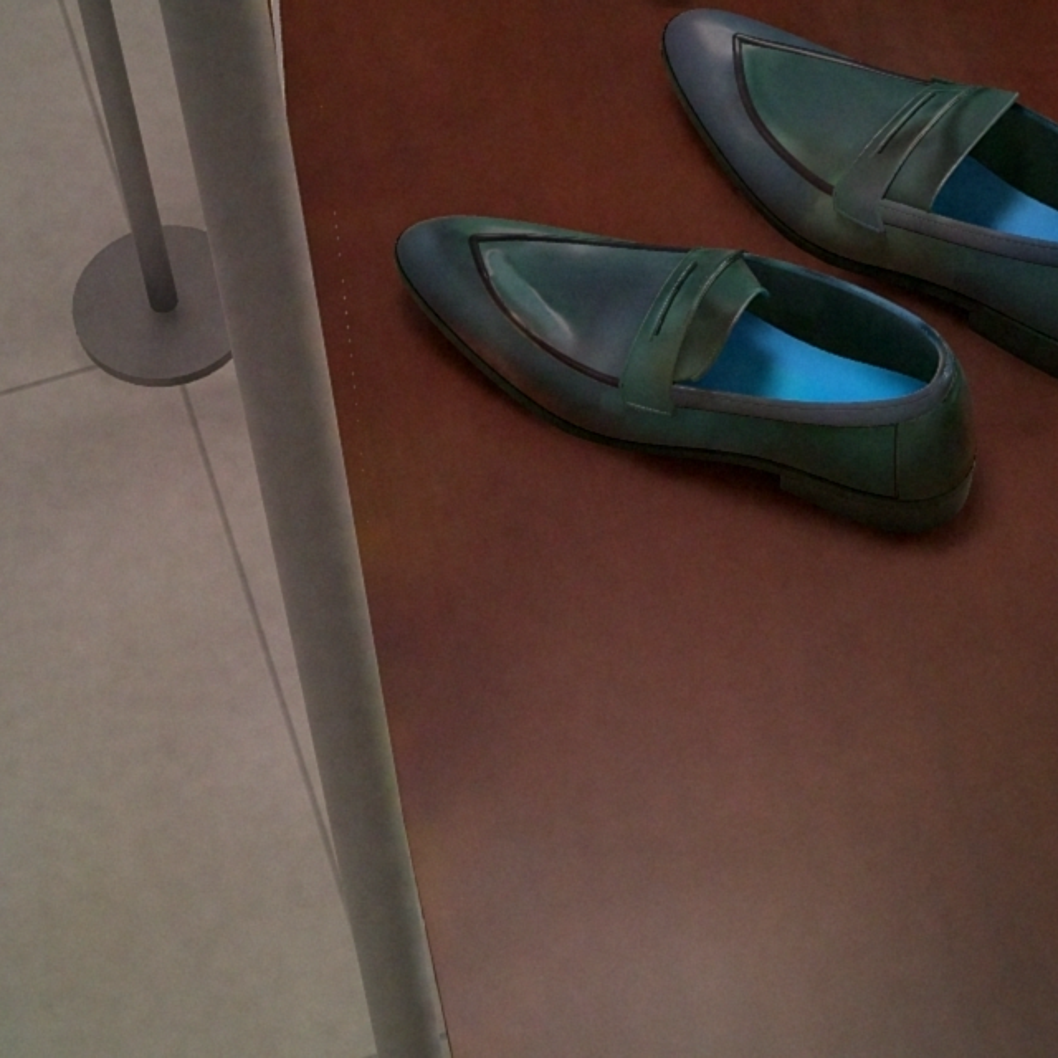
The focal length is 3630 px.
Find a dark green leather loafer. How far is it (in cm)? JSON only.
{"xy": [901, 412], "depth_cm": 170.0}
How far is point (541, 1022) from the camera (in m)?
1.66
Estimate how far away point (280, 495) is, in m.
0.90
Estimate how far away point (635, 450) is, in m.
1.81
